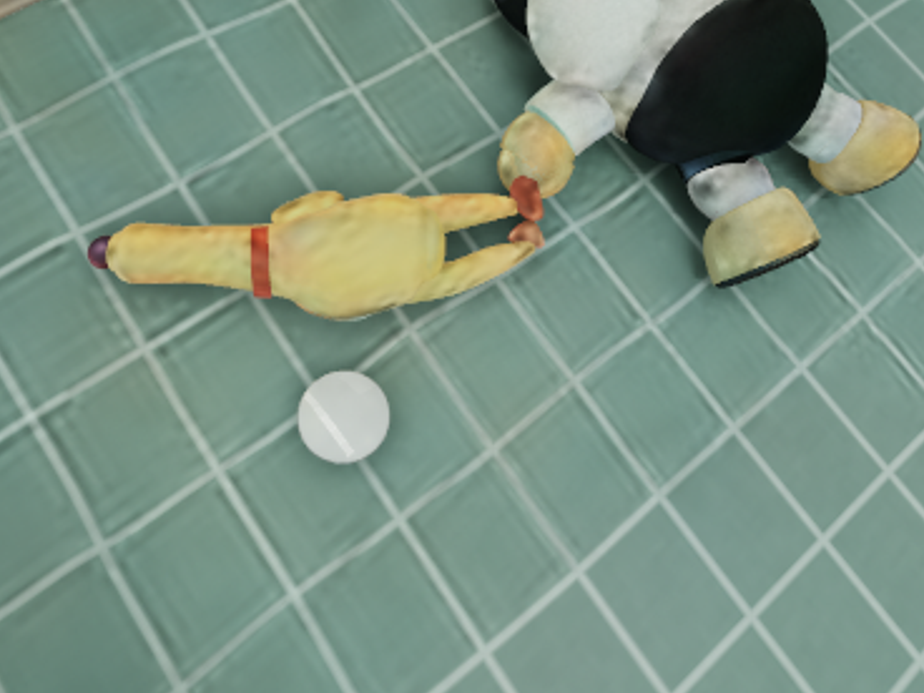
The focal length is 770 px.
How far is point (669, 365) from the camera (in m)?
0.283
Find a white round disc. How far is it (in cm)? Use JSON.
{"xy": [337, 413], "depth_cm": 24.4}
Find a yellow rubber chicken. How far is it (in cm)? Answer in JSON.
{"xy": [372, 237], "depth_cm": 24.9}
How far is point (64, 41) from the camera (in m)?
0.289
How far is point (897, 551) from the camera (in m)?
0.271
